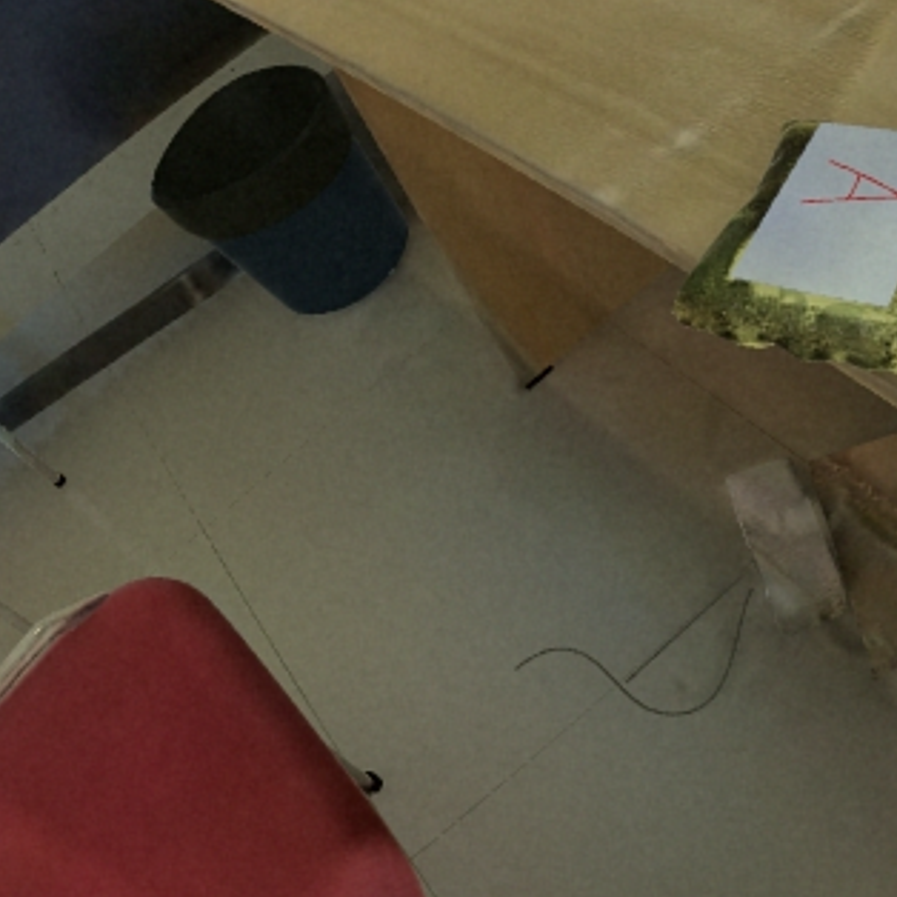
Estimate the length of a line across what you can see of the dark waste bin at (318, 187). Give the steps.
Actual size ~ 25.6 cm
Opposite edges: (227, 256), (351, 133)
Apparent size = sqrt((351 - 227)**2 + (256 - 133)**2) = 175 px
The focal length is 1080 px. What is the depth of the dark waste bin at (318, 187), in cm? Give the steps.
Depth = focal length * actual size / apparent size = 1080 * 25.6 / 175 = 158.0 cm
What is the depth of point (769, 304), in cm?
30.7
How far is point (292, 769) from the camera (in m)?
0.628
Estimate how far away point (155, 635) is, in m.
0.736
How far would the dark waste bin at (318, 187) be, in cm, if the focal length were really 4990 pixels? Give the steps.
Depth = focal length * actual size / apparent size = 4990 * 25.6 / 175 = 730.0 cm
